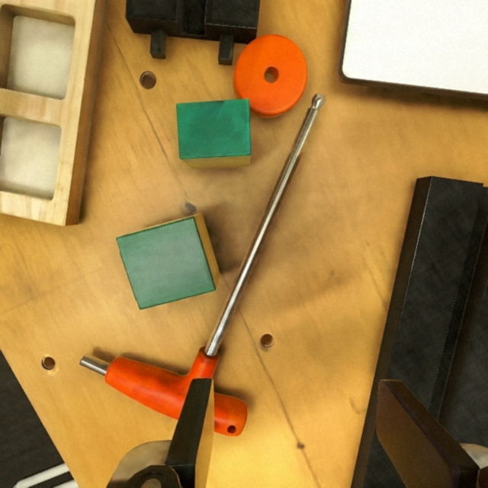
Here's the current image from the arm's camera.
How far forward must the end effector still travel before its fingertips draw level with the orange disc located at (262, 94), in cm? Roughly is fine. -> 6
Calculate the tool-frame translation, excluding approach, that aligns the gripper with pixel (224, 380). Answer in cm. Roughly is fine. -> left 3, down 4
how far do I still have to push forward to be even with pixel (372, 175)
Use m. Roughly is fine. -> 0.06
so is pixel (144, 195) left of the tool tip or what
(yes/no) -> Yes
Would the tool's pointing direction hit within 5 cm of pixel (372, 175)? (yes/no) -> No
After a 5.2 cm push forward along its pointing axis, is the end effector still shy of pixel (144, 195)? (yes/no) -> Yes
